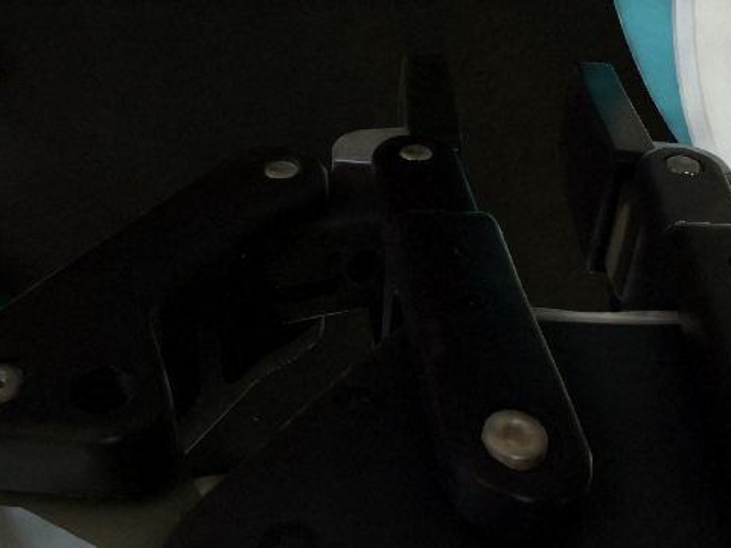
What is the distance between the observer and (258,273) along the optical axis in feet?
0.395

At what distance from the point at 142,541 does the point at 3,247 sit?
0.339m

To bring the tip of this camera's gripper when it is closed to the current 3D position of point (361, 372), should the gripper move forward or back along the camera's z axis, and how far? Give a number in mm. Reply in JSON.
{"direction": "back", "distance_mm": 76}

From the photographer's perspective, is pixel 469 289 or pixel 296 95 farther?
pixel 296 95

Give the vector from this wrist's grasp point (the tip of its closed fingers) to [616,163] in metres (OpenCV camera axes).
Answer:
(0.012, 0.015, -0.036)

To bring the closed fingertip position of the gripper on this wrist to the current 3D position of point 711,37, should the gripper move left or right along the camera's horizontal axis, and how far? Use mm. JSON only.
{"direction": "right", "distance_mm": 63}

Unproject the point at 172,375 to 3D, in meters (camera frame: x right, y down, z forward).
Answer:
(-0.024, 0.012, 0.109)

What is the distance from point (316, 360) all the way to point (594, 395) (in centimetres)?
34.7

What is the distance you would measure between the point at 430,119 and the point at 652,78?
0.230 feet

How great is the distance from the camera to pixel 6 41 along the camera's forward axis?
33.5 cm

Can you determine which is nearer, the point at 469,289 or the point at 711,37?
the point at 469,289

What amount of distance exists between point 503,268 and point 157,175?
29.8 cm

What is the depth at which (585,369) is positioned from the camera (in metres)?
0.090

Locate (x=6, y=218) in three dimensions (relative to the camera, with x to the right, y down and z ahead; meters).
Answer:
(-0.152, -0.024, 0.379)

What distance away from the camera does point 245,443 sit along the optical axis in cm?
46.1

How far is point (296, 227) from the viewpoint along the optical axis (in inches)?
4.53

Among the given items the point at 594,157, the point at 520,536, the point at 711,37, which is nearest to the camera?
the point at 520,536

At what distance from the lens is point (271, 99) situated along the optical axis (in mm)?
352

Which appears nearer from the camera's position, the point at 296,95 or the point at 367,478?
the point at 367,478

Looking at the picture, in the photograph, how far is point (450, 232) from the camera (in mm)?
97

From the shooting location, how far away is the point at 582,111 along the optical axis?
0.149 metres

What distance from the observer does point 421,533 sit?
0.237 ft

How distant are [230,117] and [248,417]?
16.5 centimetres

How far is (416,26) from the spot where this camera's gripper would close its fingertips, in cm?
18.3

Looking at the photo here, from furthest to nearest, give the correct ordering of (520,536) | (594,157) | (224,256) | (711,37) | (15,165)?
1. (15,165)
2. (711,37)
3. (594,157)
4. (224,256)
5. (520,536)

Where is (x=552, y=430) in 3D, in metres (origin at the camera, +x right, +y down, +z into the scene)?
(0.016, 0.013, 0.074)
